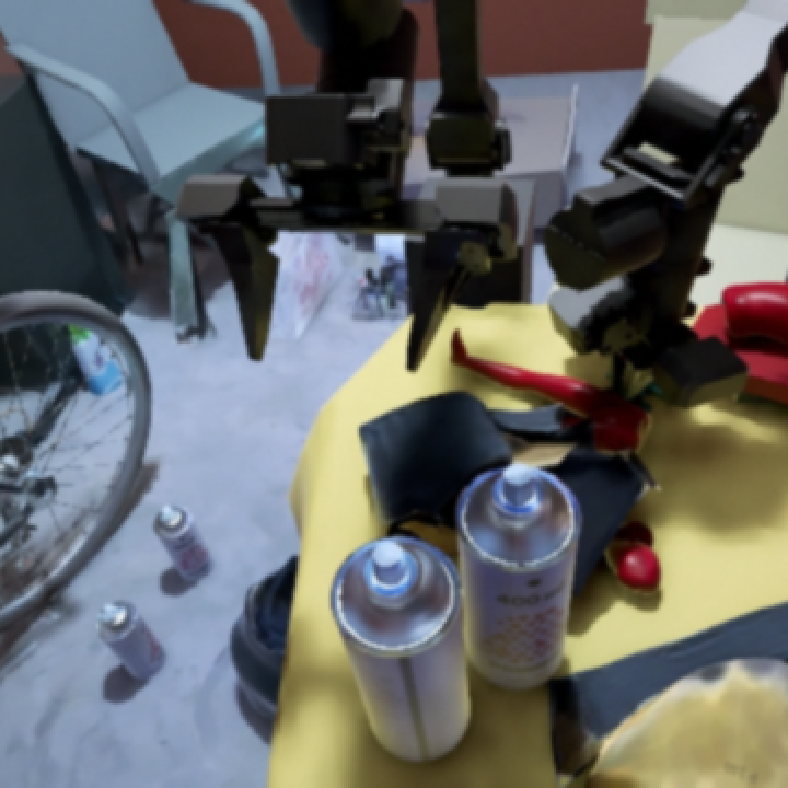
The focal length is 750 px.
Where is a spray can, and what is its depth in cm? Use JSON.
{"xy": [377, 627], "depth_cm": 37.3}
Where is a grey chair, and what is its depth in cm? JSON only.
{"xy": [119, 77], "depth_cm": 188.9}
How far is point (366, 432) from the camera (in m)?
0.63
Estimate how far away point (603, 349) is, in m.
0.56
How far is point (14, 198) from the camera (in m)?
1.67
